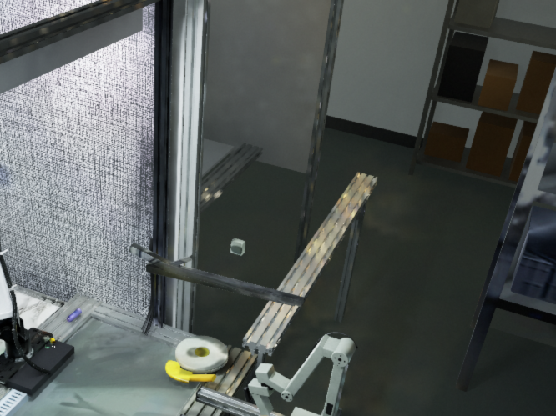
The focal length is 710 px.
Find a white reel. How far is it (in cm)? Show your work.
Location: (198, 351)
Edges: (175, 354), (228, 354)
Apparent span = 228 - 175 = 53 px
Real span ≈ 14.1 cm
Distance from the camera = focal length · real span / apparent span = 710 · 14.1 / 53 = 188.9 cm
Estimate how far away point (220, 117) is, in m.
3.09
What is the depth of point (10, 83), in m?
1.11
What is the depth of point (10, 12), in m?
1.69
